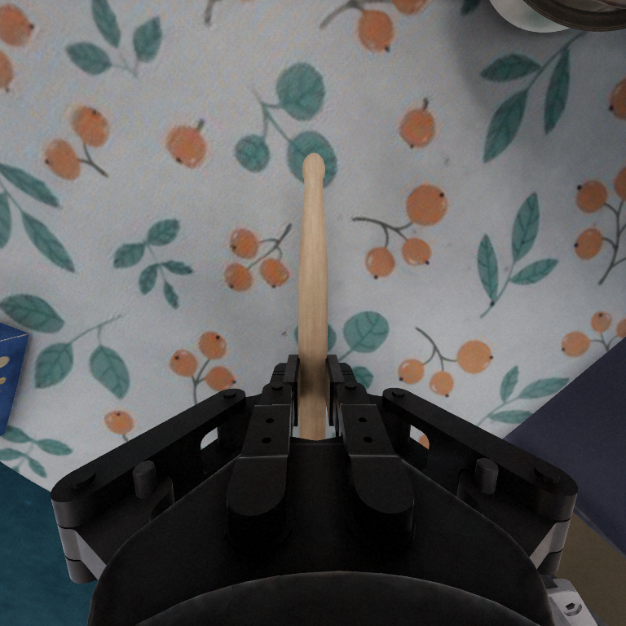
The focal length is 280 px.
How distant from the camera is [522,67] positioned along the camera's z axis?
6.74 inches

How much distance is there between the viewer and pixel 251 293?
201 millimetres

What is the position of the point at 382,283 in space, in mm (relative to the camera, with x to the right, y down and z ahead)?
(51, -22, 201)

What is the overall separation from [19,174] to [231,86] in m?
0.149

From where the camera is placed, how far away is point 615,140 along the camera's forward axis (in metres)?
0.182

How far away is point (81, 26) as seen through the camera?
162mm

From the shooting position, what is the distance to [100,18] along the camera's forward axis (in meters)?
0.161

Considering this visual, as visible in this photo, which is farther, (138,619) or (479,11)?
(479,11)

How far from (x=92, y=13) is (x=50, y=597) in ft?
1.567

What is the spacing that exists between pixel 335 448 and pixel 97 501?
60 millimetres

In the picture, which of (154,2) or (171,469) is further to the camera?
(154,2)

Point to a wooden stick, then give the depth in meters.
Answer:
(308, 354), 0.144 meters

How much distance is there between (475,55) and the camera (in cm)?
16.9

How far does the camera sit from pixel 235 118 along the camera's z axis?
0.571ft

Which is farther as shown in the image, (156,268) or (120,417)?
(120,417)

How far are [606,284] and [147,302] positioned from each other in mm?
337

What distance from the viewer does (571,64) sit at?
17.1 centimetres

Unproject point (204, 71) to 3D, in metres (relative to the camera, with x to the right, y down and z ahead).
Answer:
(-0.066, -0.147, 0.168)
